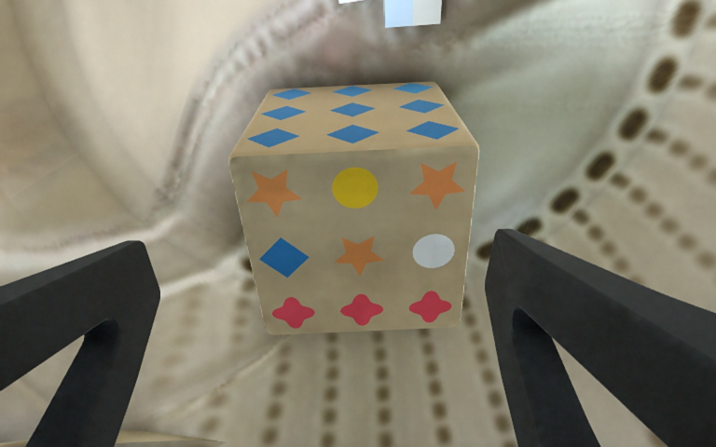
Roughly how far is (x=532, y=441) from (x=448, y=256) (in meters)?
0.05

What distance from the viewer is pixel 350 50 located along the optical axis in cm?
13.4

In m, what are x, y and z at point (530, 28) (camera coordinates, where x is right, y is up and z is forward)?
(0.053, 0.060, 0.132)

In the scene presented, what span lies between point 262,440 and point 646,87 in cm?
16.5

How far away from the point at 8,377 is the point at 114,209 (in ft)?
0.36

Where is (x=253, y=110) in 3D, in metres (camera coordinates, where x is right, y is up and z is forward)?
(-0.035, 0.038, 0.144)

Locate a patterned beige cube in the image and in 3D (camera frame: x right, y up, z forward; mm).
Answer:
(337, 215), at (-5, 2, 101)

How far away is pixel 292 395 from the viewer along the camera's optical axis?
0.487 ft

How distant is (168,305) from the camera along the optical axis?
0.15 m

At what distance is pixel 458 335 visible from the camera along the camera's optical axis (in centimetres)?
16.1

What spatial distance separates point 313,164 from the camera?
0.09 m

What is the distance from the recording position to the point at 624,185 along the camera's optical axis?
0.14 m

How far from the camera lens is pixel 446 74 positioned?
139 millimetres

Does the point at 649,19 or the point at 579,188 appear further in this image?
the point at 579,188

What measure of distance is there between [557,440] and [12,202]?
143 mm

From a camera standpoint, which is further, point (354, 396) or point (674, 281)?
point (354, 396)

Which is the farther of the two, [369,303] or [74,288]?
[369,303]

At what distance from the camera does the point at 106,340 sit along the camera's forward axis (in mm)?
72
